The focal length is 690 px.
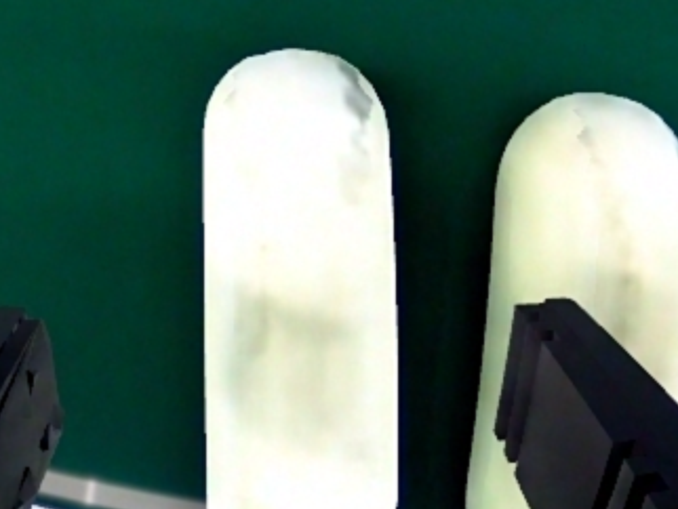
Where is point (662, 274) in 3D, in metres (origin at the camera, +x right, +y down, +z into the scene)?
(0.050, 0.003, 0.098)

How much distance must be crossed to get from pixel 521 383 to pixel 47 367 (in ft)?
0.158

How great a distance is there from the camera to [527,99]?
0.482 feet

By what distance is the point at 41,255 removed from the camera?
13.1 cm

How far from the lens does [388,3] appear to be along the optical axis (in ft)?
0.478

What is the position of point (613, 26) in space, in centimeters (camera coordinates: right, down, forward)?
(6.7, -5.4, 15.2)

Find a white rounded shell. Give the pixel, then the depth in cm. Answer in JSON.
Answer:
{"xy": [325, 245], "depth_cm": 9.3}

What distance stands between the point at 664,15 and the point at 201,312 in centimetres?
13.3

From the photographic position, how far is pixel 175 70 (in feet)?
0.455

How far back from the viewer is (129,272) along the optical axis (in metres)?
0.133

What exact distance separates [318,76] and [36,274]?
72mm

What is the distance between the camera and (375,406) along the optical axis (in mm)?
94

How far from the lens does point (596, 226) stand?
0.102m

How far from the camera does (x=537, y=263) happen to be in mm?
112

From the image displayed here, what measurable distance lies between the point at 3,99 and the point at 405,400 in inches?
4.18
